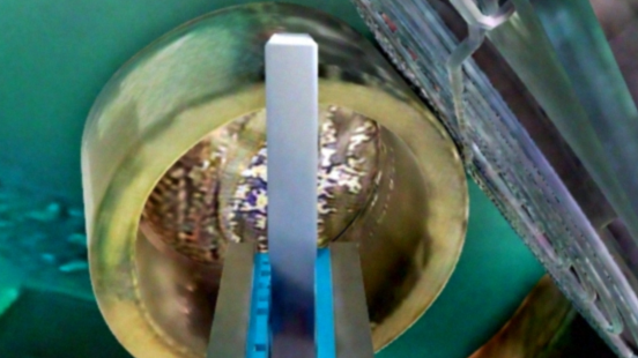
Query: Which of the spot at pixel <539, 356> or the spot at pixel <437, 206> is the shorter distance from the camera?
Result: the spot at pixel <437, 206>
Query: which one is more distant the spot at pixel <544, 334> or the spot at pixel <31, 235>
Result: the spot at pixel <544, 334>
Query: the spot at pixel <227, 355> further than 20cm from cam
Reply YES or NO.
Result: NO
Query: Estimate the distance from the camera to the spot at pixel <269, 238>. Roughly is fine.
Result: 16cm
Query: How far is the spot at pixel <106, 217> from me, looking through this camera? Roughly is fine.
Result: 17cm
